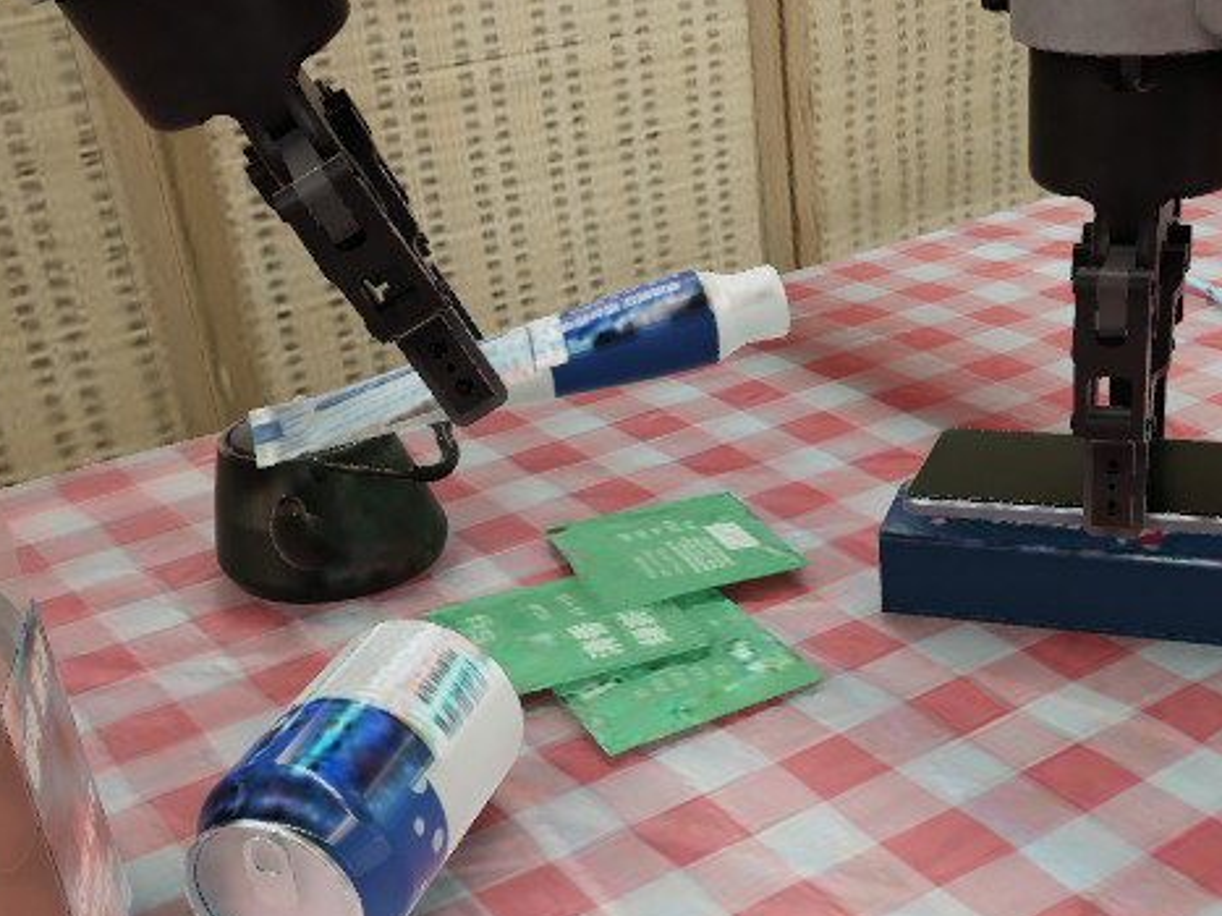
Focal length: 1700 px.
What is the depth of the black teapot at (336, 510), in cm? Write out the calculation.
Real span ≈ 9.3 cm
Edge pixels: (215, 509), (444, 512)
Span in the image = sqrt((444 - 215)^2 + (512 - 509)^2) = 229 px
Distance = focal length * real span / span in the image = 1700 * 9.3 / 229 = 69.0 cm
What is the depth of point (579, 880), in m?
0.541
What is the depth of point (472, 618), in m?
0.683
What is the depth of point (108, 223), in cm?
108.1
